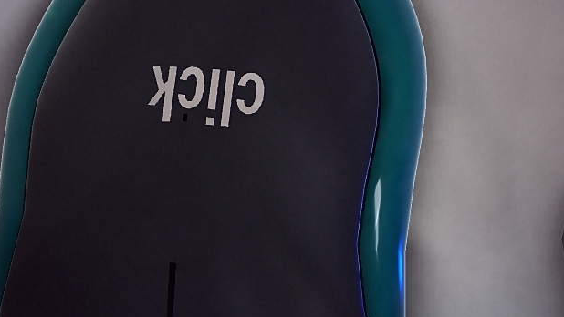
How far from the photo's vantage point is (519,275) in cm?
12.7

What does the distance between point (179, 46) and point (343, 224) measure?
0.094 feet

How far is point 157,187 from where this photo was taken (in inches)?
3.81

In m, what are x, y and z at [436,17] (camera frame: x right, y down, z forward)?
(0.024, -0.022, 0.133)

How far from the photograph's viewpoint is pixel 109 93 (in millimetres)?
100

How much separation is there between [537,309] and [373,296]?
37 mm

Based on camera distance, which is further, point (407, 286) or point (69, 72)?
point (407, 286)

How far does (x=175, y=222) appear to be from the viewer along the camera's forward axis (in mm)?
97

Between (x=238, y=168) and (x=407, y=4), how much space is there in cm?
3.8

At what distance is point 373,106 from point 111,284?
3.8 cm

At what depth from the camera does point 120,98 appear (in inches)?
3.91

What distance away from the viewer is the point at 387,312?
0.333 ft

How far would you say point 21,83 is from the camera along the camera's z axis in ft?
0.368

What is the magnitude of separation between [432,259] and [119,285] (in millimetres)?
52

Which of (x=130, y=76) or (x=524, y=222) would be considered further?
(x=524, y=222)

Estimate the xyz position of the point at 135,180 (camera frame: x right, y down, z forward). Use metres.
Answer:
(-0.017, 0.003, 0.097)

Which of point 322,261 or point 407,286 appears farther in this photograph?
point 407,286

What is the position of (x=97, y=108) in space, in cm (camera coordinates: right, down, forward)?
(-2.2, -0.6, 10.0)

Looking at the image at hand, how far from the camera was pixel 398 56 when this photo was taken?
0.364 ft

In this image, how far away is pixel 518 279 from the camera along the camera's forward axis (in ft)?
0.415

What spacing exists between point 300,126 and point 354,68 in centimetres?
1.2
